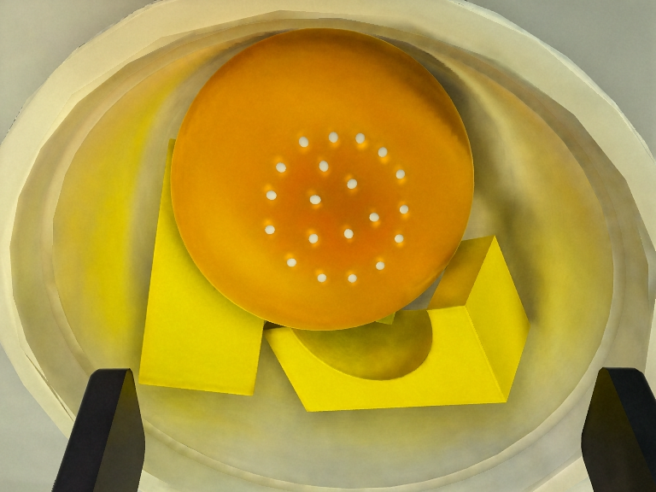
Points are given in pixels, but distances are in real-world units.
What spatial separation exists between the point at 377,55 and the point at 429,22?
0.04 meters

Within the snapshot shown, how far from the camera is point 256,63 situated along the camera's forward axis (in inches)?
6.85

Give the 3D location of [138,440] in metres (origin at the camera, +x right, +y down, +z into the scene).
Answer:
(-0.033, 0.034, 0.134)

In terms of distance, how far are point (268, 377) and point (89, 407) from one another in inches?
4.73

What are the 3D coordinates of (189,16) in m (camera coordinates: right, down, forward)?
(-0.024, -0.040, 0.137)

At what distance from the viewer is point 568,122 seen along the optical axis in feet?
0.48

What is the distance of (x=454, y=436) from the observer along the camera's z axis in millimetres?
215

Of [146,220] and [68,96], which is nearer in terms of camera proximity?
[68,96]

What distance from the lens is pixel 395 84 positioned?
17.6 cm

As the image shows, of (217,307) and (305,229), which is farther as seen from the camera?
(217,307)

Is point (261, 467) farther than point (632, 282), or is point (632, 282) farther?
point (261, 467)

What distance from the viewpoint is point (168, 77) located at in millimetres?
179

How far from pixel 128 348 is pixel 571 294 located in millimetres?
118

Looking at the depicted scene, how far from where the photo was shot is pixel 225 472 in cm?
21.6

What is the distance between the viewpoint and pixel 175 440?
8.35 inches

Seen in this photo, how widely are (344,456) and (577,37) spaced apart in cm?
13.0

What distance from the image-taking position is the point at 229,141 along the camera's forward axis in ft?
0.57
